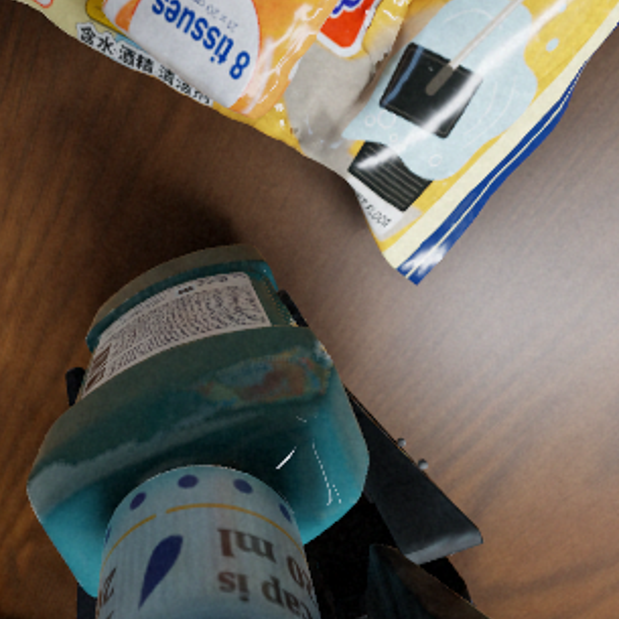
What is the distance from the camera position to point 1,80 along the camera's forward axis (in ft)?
0.715

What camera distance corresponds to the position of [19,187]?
23.6cm

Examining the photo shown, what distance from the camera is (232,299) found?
16.3cm

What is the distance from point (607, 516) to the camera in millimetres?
283

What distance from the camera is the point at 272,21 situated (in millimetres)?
147

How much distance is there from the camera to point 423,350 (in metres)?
0.256

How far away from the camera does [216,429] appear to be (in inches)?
3.88

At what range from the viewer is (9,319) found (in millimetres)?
265

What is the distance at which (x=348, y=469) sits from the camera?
110 millimetres
